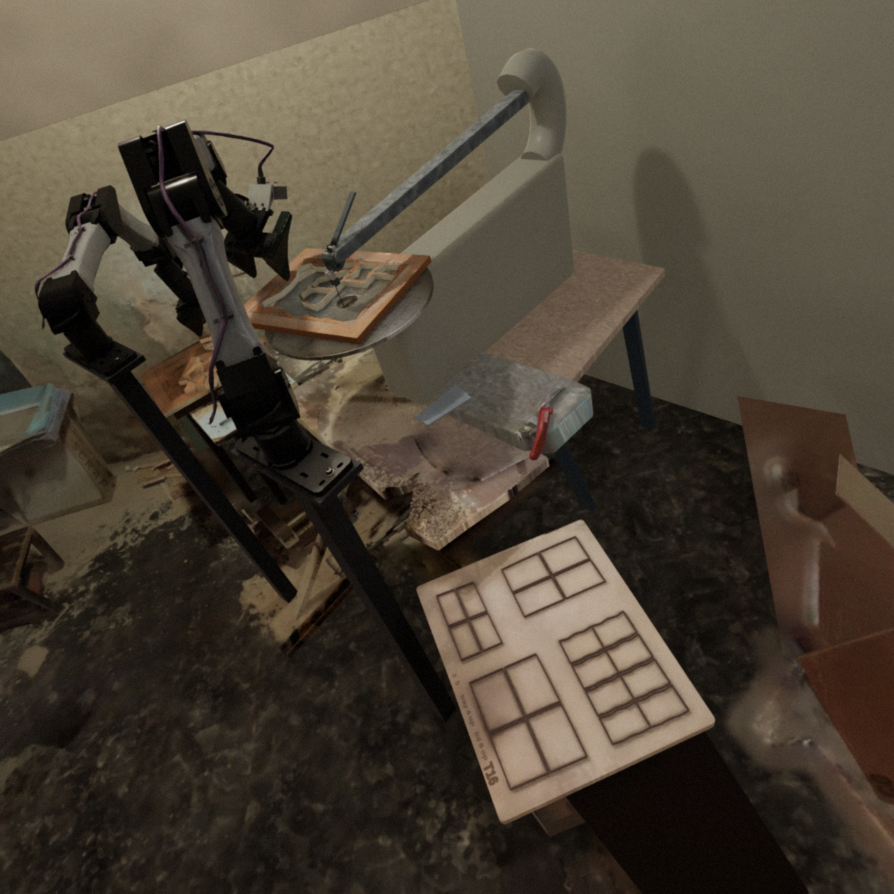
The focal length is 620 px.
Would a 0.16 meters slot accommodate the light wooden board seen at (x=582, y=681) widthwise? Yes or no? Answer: No
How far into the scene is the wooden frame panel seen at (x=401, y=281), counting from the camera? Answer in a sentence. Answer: The distance between the camera and the wooden frame panel seen at (x=401, y=281) comes out to 1.135 meters.
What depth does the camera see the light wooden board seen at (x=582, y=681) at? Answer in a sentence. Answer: The distance between the lens and the light wooden board seen at (x=582, y=681) is 0.945 meters.
